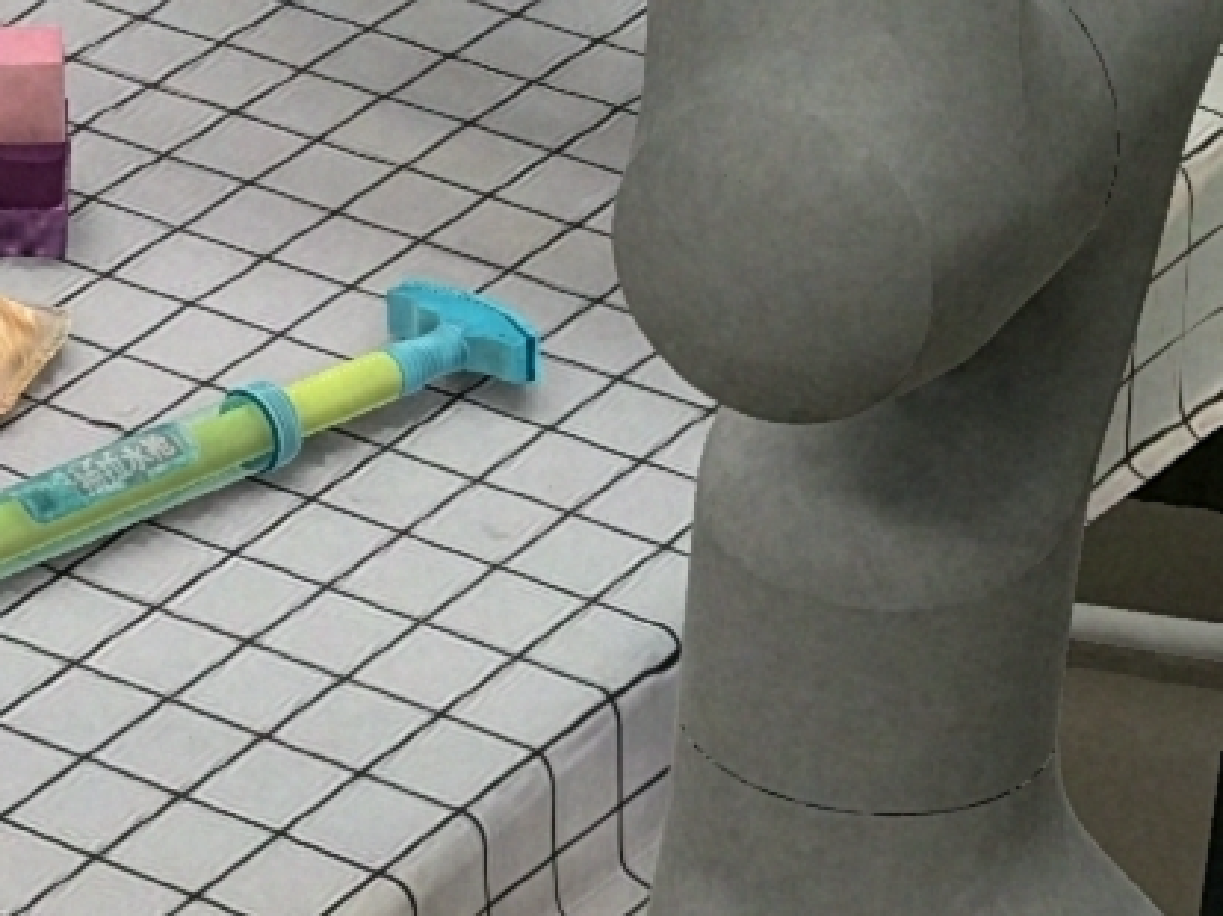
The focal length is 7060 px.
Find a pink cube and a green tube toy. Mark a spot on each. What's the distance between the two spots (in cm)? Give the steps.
Pink cube: pixel (31, 81), depth ≈ 257.1 cm
Green tube toy: pixel (128, 471), depth ≈ 240.0 cm
Offset in the image plane ≈ 15.5 cm
Depth offset = 257.1 - 240.0 = 17.1 cm
Distance = √(offset in the image plane² + depth offset²) = √(15.5² + 17.1²) = 23.1 cm
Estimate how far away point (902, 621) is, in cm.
196.7
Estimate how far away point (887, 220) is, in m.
1.83
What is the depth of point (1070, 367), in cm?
197.6
